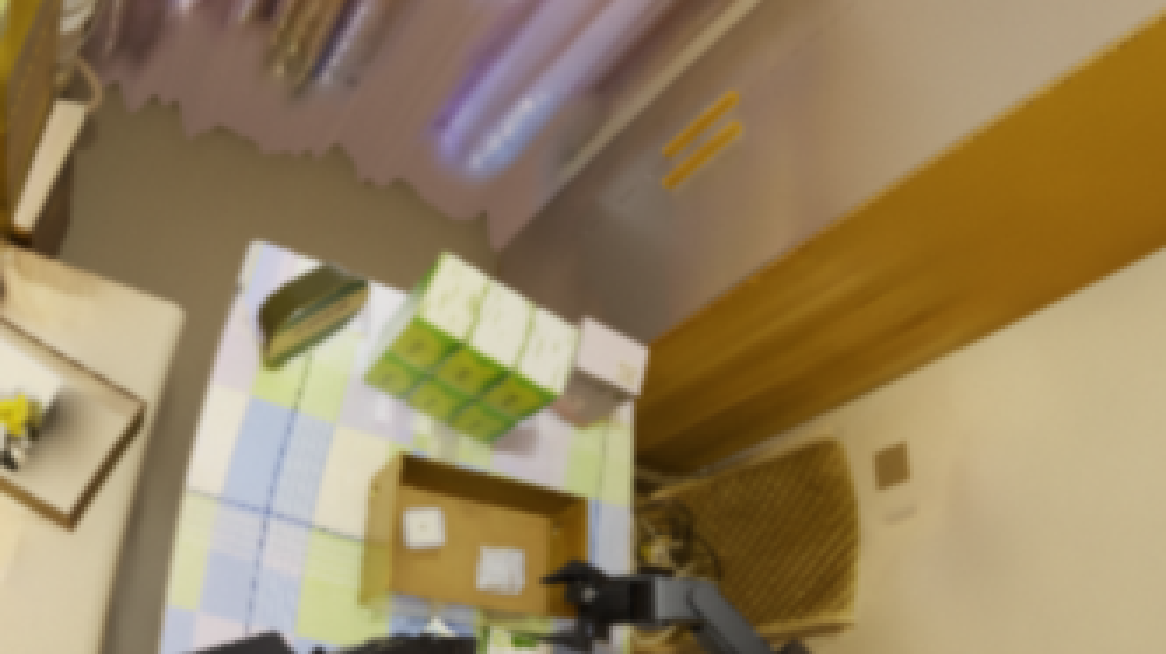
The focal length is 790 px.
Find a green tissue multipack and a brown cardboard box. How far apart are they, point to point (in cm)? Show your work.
Green tissue multipack: at (505, 368), depth: about 113.4 cm
Brown cardboard box: at (481, 505), depth: about 130.8 cm
Offset in the image plane: about 23.6 cm
Depth offset = 130.8 - 113.4 = 17.4 cm
Straight-line distance = sqrt(offset in the image plane^2 + depth offset^2) = sqrt(23.6^2 + 17.4^2) = 29.3 cm
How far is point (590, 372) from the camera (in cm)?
133.1
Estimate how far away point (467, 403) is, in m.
1.24
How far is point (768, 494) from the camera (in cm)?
177.9
